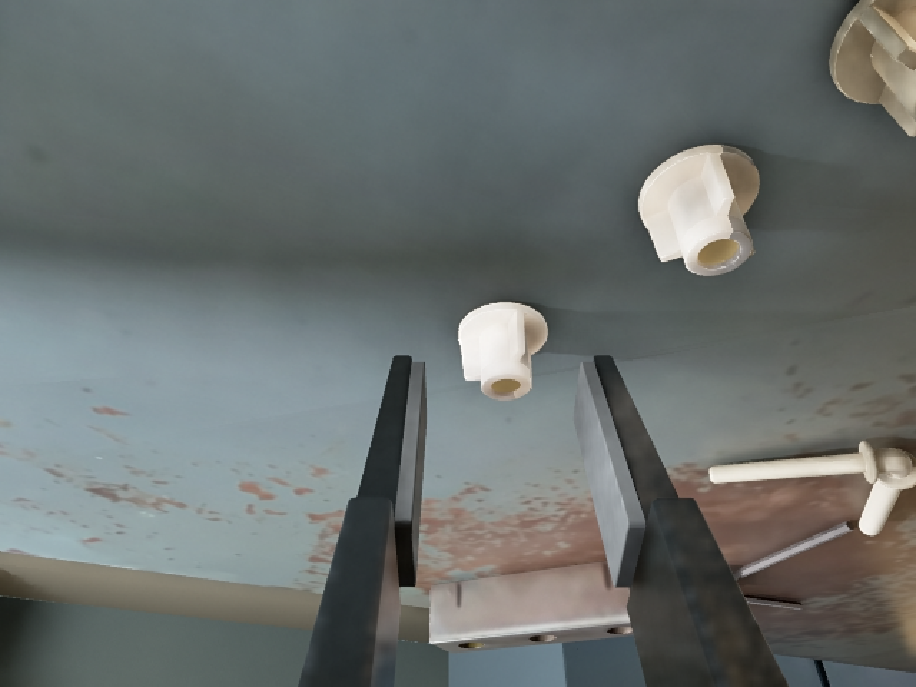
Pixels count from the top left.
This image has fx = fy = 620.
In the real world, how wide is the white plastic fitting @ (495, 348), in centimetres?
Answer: 2.1
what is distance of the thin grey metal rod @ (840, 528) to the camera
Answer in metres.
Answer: 0.278
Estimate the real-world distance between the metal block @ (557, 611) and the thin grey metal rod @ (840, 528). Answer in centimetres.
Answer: 13.8
